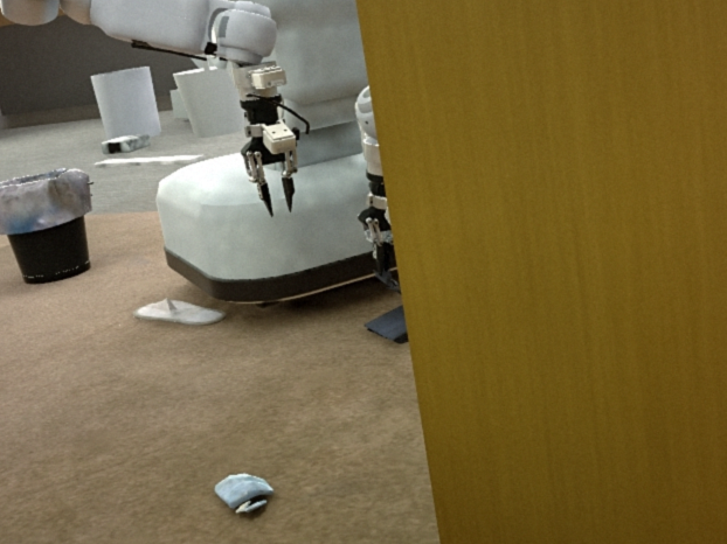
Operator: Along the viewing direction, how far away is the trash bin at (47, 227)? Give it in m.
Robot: approximately 2.52 meters
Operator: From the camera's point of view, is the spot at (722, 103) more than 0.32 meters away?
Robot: yes
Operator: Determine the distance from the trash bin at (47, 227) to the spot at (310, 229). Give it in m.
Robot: approximately 0.97 meters
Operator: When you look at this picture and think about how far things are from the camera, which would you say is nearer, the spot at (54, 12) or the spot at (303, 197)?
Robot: the spot at (54, 12)
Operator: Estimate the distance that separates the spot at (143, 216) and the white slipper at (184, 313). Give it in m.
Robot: approximately 1.32 meters
